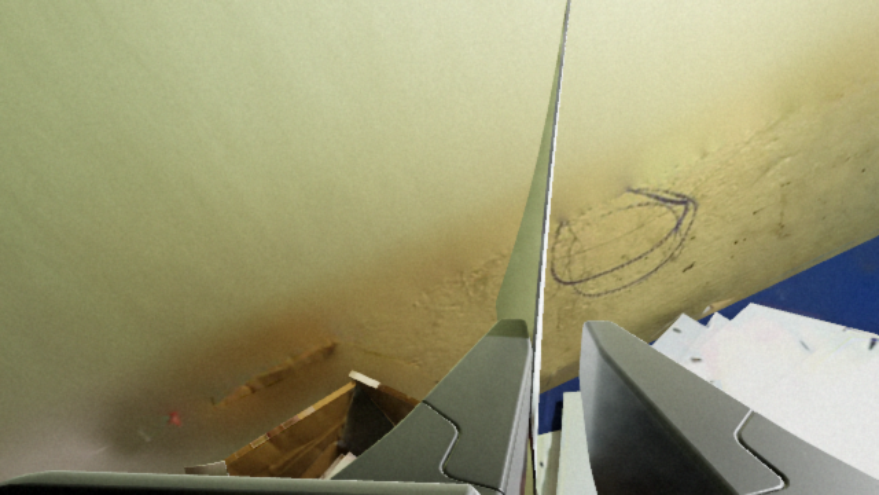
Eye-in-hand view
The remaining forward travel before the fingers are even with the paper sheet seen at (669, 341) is 37.0cm.
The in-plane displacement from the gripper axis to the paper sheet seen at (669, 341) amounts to 13.0cm to the right and 19.7cm down.
